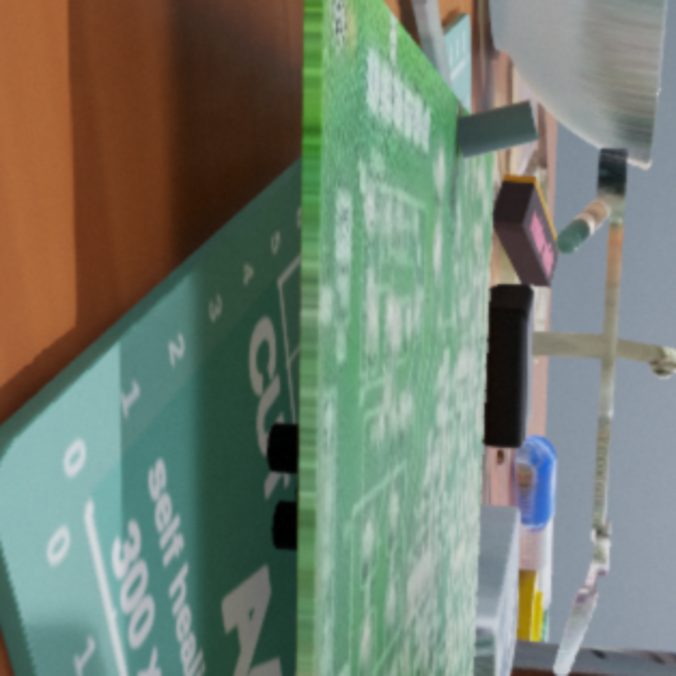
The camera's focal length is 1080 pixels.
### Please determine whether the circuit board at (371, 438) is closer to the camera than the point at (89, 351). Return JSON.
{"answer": false}

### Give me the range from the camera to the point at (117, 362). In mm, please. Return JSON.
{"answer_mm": 86}

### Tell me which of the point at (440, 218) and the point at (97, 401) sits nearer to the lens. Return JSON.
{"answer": "point at (97, 401)"}

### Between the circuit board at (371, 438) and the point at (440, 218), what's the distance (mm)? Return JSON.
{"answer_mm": 47}

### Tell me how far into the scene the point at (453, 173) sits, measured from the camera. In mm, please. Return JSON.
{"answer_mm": 160}

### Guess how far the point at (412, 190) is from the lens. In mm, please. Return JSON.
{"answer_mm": 129}

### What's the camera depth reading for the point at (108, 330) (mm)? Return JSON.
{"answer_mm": 88}

